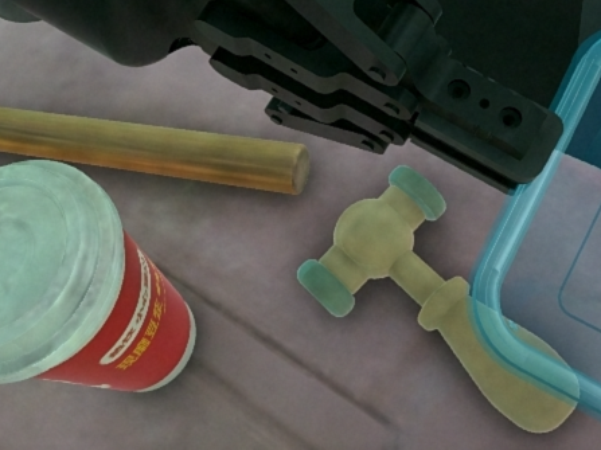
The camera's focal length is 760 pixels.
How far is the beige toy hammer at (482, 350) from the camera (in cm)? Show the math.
Actual span: about 12.2 cm
Edge pixels: (344, 212), (557, 425)
Span in pixels = sqrt((557 - 344)^2 + (425 - 212)^2) = 301 px
Depth = focal length * actual span / span in pixels = 760 * 12.2 / 301 = 30.8 cm
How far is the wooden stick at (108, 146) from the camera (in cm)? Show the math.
Actual span: about 2.5 cm
Edge pixels: (105, 166), (112, 120)
Span in pixels = sqrt((112 - 105)^2 + (166 - 120)^2) = 47 px
Depth = focal length * actual span / span in pixels = 760 * 2.5 / 47 = 40.4 cm
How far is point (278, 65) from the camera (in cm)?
22.4
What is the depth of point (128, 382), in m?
0.332
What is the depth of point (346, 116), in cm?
24.6
